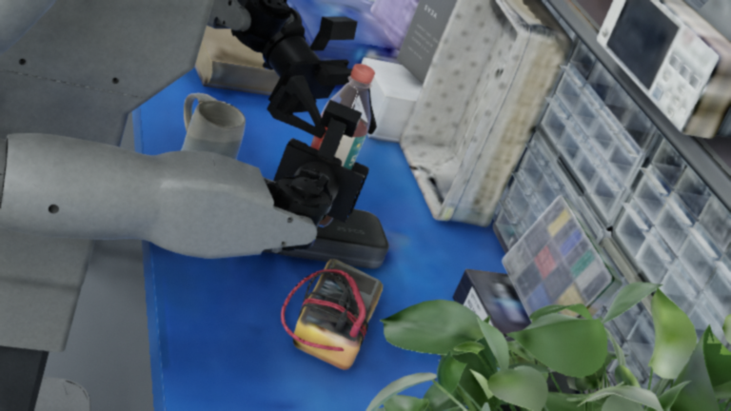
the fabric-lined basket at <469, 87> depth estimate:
6 ft
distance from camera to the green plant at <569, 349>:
4 ft
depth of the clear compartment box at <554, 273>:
5 ft
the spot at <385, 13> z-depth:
7 ft
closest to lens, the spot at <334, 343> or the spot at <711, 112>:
the spot at <711, 112>
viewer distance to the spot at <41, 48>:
4 ft
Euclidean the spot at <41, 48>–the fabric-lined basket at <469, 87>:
3 ft
